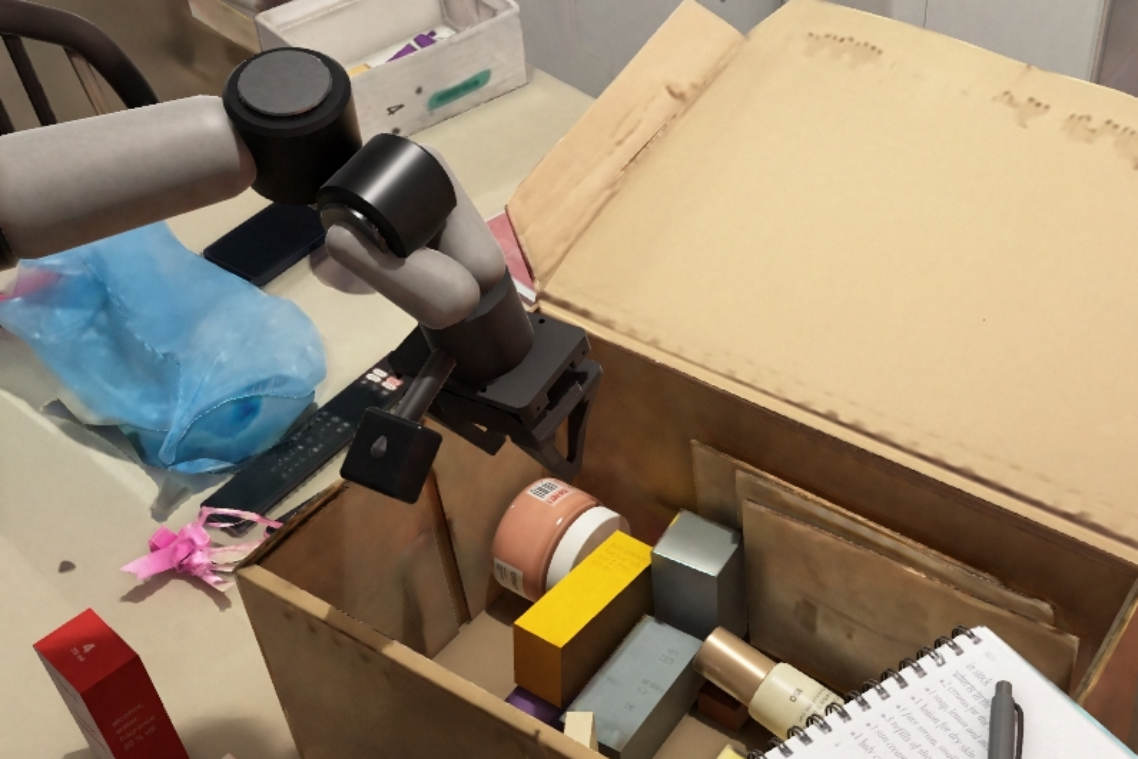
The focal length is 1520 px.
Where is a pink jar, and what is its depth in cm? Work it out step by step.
Location: (516, 560)
Edge pixels: (503, 586), (570, 485)
Span in pixels = √((570 - 503)² + (586 - 485)²) = 121 px
True span ≈ 9.0 cm
Distance from the camera = focal length · true span / span in pixels = 1520 · 9.0 / 121 = 113.1 cm
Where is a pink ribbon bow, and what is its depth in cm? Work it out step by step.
Location: (179, 546)
Edge pixels: (196, 575), (205, 507)
Span in pixels = √((205 - 196)² + (575 - 507)²) = 69 px
True span ≈ 5.4 cm
Distance from the camera = focal length · true span / span in pixels = 1520 · 5.4 / 69 = 119.0 cm
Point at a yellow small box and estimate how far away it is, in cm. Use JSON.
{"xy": [586, 605], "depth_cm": 104.2}
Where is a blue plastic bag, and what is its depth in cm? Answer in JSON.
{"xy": [159, 341], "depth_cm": 128.3}
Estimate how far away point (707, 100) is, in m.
1.175
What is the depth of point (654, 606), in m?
1.104
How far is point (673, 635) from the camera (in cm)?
108.3
